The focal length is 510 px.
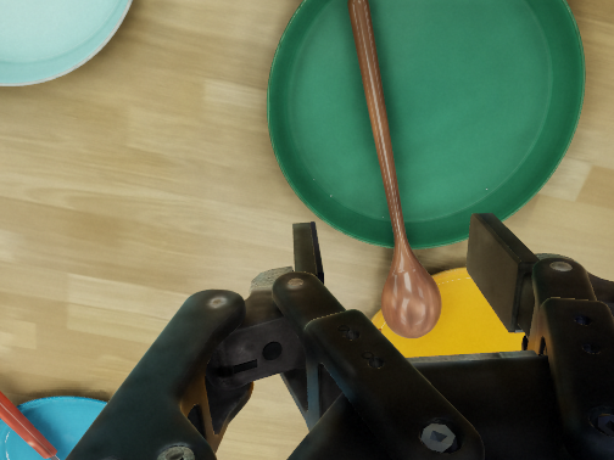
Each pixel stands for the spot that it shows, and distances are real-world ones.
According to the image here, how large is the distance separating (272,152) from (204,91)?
0.057m

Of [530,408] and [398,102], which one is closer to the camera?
[530,408]

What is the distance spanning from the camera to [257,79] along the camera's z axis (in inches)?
12.44

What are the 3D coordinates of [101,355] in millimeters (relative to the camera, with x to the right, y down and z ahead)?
(-167, 103, 414)

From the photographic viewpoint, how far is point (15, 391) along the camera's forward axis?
43.3cm

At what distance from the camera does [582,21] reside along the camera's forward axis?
29.8 cm

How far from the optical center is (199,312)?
0.368ft

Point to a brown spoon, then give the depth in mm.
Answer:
(407, 309), 345 mm

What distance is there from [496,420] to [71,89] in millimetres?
321

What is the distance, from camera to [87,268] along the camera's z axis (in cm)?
37.8

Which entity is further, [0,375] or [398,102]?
[0,375]

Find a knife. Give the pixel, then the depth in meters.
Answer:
(7, 408), 0.414 meters

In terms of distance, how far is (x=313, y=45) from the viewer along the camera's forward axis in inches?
11.97

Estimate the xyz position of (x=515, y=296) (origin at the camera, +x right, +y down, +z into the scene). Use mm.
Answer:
(56, 18, 136)

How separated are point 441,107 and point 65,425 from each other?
40.6cm

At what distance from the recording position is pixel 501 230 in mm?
152

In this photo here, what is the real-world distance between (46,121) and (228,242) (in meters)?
0.142

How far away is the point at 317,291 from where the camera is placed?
118 mm

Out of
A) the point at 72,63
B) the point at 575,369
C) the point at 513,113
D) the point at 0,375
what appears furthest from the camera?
the point at 0,375
